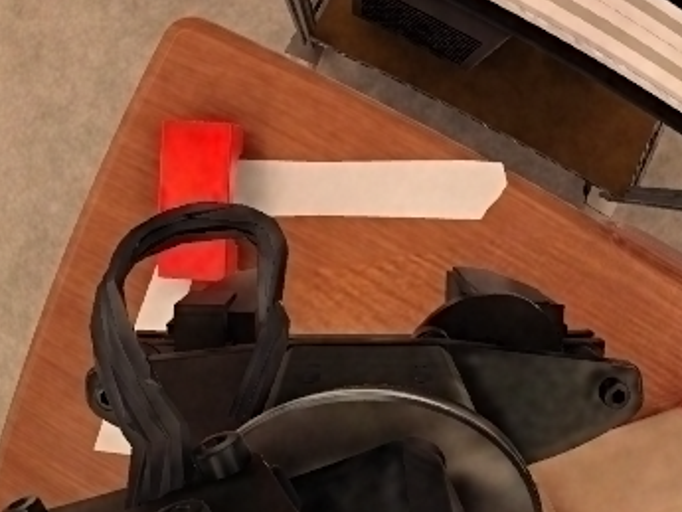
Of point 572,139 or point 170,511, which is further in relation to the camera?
point 572,139

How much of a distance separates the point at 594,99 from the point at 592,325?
1.837ft

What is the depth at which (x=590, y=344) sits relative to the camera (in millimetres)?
121

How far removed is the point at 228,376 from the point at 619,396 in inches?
2.74

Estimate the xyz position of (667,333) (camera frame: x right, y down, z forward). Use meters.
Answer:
(0.154, 0.038, 0.268)

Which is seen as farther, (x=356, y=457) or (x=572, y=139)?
(x=572, y=139)

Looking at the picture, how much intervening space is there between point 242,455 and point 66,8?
102.4cm

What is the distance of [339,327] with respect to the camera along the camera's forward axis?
0.269 metres

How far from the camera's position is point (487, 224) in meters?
0.262

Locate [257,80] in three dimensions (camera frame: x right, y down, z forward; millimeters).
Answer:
(-35, -74, 255)

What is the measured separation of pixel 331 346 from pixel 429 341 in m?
0.017

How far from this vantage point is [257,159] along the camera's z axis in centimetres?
26.0

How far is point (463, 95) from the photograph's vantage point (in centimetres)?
73.7

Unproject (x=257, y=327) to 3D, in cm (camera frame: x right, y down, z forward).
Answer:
(-1.7, 1.4, 12.6)

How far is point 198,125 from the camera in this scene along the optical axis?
9.11 inches

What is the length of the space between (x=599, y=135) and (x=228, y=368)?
74.5cm

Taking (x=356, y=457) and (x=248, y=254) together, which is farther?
(x=248, y=254)

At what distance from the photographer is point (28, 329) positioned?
95.7cm

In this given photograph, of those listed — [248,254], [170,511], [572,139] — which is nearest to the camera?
[170,511]

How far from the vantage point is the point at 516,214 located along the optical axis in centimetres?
26.1

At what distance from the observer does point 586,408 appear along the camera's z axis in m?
0.105

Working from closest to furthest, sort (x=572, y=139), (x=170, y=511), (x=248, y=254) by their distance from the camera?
(x=170, y=511), (x=248, y=254), (x=572, y=139)

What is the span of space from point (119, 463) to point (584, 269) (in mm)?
235
